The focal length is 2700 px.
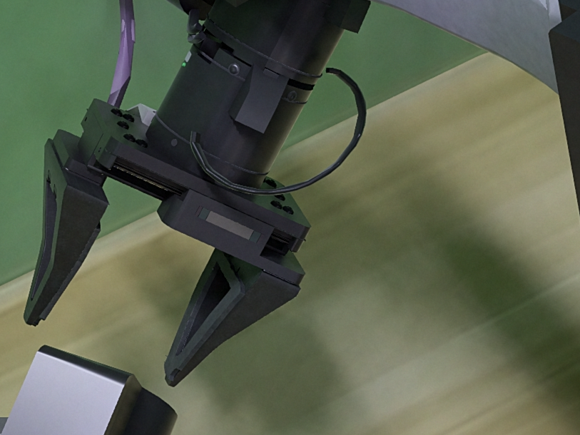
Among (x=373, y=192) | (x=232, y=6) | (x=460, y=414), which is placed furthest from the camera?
(x=373, y=192)

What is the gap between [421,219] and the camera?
1456mm

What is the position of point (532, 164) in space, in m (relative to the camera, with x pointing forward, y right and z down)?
(1.480, 0.133, -0.029)

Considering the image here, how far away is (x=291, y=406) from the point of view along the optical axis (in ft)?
4.526

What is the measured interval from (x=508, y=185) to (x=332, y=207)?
0.097 metres

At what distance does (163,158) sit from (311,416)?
0.239 meters

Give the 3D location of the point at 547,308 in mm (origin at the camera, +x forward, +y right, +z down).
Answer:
(1418, 135, 48)

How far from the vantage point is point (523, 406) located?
1380mm

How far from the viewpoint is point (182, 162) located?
1190 millimetres

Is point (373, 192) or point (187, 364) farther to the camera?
point (373, 192)

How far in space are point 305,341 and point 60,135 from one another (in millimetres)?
238

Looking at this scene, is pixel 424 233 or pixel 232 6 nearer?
pixel 232 6

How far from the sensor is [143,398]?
0.993m

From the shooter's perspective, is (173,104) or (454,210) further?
(454,210)

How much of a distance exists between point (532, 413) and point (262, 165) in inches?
10.00

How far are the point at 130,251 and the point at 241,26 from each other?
29.0cm

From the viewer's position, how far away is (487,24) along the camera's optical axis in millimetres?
1040

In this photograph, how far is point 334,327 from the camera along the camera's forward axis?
1.411 m

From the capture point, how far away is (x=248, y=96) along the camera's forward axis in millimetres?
1174

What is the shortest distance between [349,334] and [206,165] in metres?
0.259

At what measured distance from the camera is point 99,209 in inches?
46.40

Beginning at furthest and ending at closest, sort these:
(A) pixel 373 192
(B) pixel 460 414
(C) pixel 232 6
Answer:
(A) pixel 373 192 > (B) pixel 460 414 > (C) pixel 232 6

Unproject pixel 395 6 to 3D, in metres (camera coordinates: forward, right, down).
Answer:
(1.086, 0.042, -0.085)
